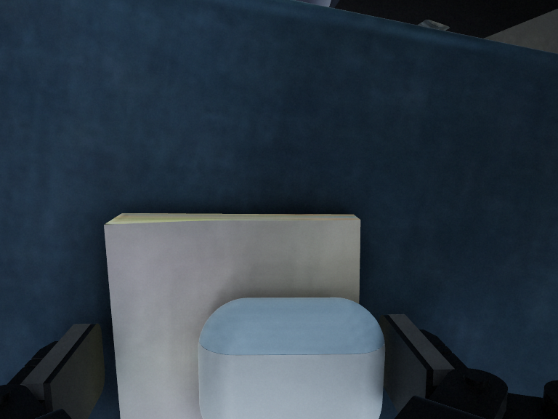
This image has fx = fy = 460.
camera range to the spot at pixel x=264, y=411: 12.6 cm
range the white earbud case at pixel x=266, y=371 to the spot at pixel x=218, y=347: 1.4 cm
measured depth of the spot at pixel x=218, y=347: 12.3 cm
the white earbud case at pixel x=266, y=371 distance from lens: 12.4 cm
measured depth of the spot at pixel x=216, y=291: 13.9 cm
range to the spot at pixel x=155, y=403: 13.9 cm
